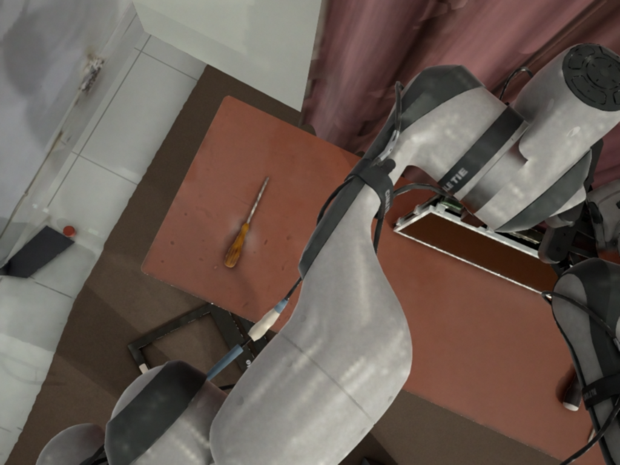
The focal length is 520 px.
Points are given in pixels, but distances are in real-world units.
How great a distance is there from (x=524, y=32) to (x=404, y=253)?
59.4 cm

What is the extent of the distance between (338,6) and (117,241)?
3.302 ft

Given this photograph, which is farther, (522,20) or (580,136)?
(522,20)

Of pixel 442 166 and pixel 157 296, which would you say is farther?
pixel 157 296

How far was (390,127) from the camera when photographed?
47.4 cm

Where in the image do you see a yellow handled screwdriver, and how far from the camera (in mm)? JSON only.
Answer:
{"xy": [228, 260], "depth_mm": 1097}

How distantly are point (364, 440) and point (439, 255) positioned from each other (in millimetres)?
707

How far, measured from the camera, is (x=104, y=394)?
150.3 centimetres

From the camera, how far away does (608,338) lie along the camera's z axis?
539mm

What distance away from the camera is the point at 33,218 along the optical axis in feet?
5.08

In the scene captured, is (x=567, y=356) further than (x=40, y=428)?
No

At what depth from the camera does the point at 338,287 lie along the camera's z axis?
1.372 ft

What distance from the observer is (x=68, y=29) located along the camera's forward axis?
49.85 inches

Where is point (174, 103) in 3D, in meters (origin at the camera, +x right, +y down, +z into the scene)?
(-0.430, -0.409, 1.639)

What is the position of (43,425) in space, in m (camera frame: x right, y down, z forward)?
(-0.759, 0.550, 1.474)

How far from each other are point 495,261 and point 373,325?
73.6 cm

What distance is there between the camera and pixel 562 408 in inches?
45.59

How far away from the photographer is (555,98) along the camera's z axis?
1.456 ft
